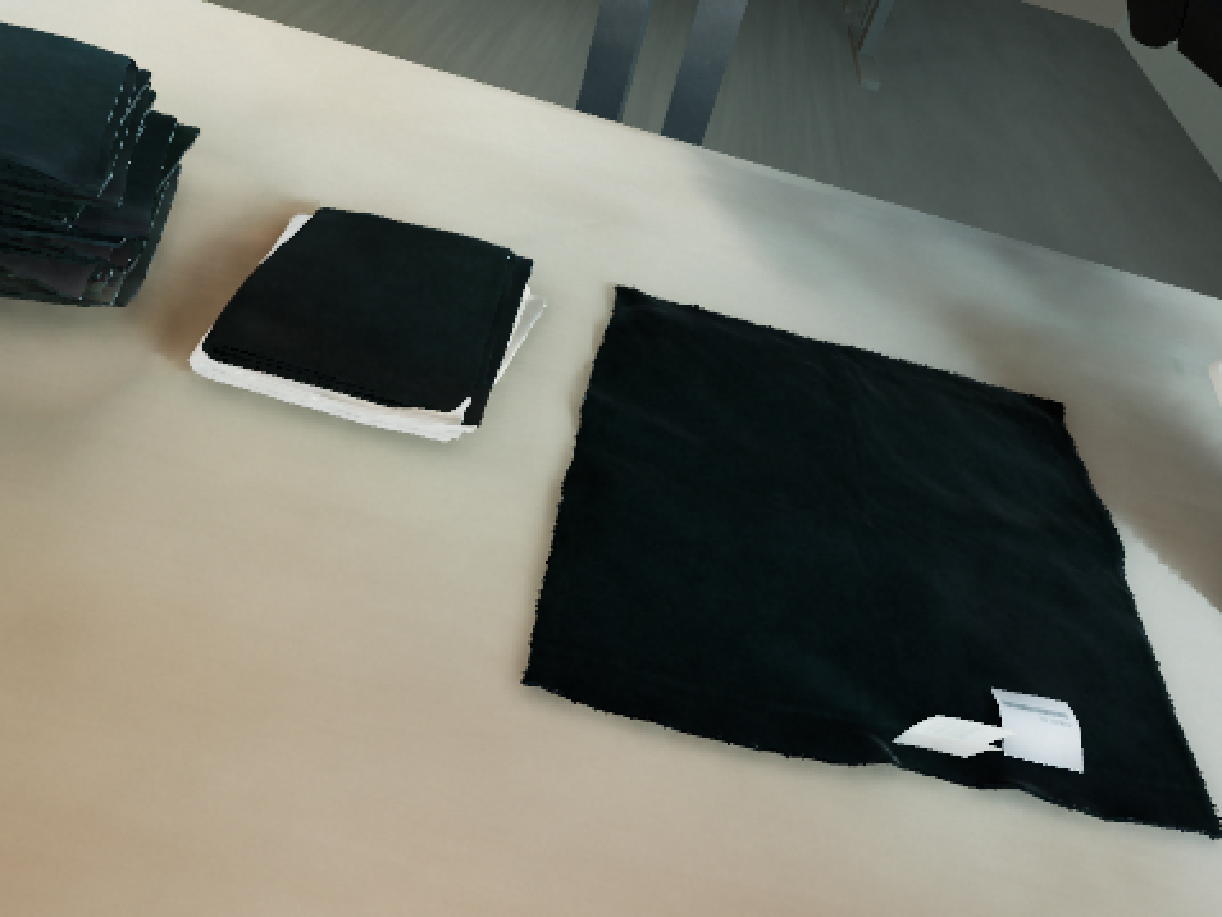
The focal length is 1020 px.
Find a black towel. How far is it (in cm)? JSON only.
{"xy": [867, 523], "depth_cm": 54.1}
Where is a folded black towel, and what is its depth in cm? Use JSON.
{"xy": [24, 103], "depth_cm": 49.7}
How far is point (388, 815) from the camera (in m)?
0.358
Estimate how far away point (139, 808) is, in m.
0.339
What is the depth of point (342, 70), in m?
0.825
